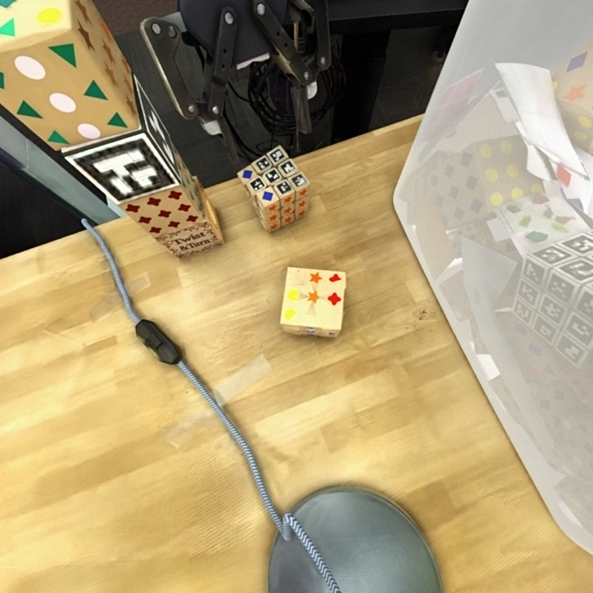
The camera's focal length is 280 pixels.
What's the distance from my viewpoint to the desk lamp at [383, 560]? Roughly is fine. Reply in plain English. Answer: From the viewpoint of this photo, the desk lamp at [383, 560] is 0.24 metres away.
What's the distance from my viewpoint to the lamp cord switch at [149, 332]? Roughly is fine. Reply in plain English. Answer: From the viewpoint of this photo, the lamp cord switch at [149, 332] is 0.30 metres away.
What's the distance from my viewpoint to the puzzle box at [189, 237]? Roughly is fine. Reply in plain English. Answer: From the viewpoint of this photo, the puzzle box at [189, 237] is 0.30 metres away.
What's the distance from my viewpoint to the wooden cube at [308, 311]? Roughly is fine. Reply in plain English. Answer: From the viewpoint of this photo, the wooden cube at [308, 311] is 0.26 metres away.
